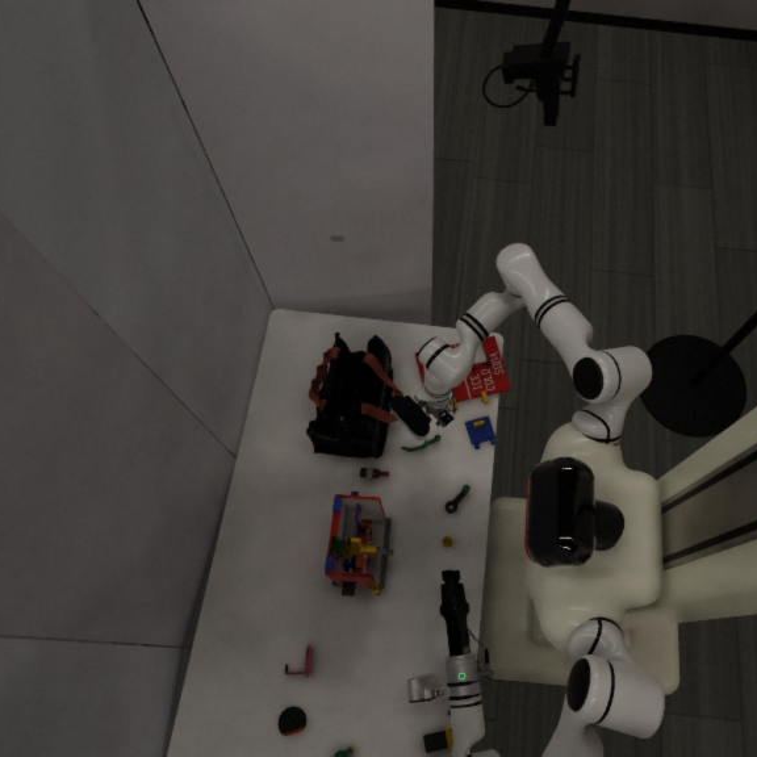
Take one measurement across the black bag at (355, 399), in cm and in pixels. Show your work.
Real size ≈ 24.7 cm
Edge pixels: (351, 457), (359, 350)
Size in the image = sqrt((359 - 351)^2 + (457 - 350)^2) = 107 px
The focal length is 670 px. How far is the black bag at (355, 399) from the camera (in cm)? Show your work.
Depth = focal length * real size / size in the image = 670 * 24.7 / 107 = 154.7 cm
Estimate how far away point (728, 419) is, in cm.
241.1
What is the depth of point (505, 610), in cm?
185.3
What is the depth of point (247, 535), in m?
1.49
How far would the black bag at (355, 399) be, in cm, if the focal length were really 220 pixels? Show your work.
Depth = focal length * real size / size in the image = 220 * 24.7 / 107 = 50.8 cm
